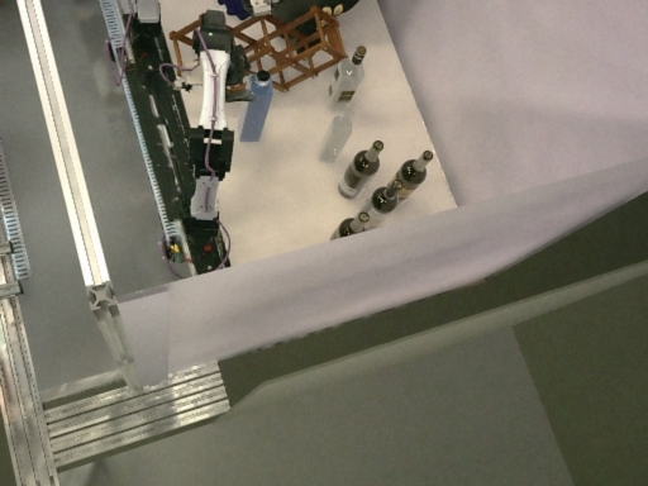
The direct distance between the blue square bottle seen at (253, 127) and the clear liquor bottle seen at (352, 74) works out to 31cm.
The direct distance between the dark wine bottle seen at (356, 171) and the clear slim bottle seen at (333, 143) works out to 12cm.
The direct distance between the brown wooden wine rack seen at (334, 37) and the spot at pixel (420, 263) works out to 88cm.
The direct distance between the spot at pixel (541, 227) and the spot at pixel (18, 320) works out to 126cm.
The direct distance between the spot at pixel (470, 52) and the spot at pixel (628, 42) works out to 56cm.
The direct distance between the spot at pixel (165, 170) and the spot at pixel (282, 323) works out to 62cm.
The range from the camera to the dark wine bottle seen at (356, 171) is 178cm.
The depth of the clear liquor bottle seen at (352, 74) is 184cm.
